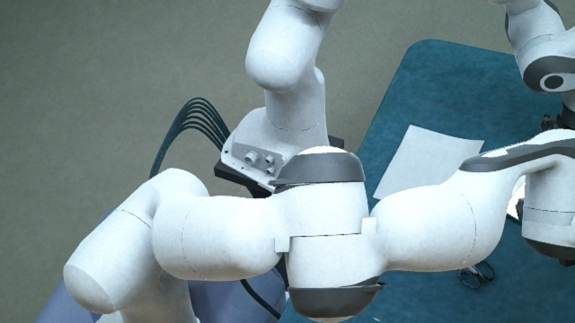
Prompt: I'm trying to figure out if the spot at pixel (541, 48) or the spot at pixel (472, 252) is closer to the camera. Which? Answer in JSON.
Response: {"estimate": "spot at pixel (472, 252)"}

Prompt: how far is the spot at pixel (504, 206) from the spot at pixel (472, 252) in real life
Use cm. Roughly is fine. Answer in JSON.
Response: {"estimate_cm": 9}

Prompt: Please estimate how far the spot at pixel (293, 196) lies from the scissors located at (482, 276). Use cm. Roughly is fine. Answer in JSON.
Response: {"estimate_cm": 69}

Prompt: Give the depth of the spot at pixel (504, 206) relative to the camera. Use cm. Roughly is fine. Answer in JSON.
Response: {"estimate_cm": 135}

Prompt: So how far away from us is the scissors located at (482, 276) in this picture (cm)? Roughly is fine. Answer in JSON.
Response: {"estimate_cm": 186}

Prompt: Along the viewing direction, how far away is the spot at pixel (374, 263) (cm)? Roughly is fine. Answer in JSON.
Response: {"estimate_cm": 128}

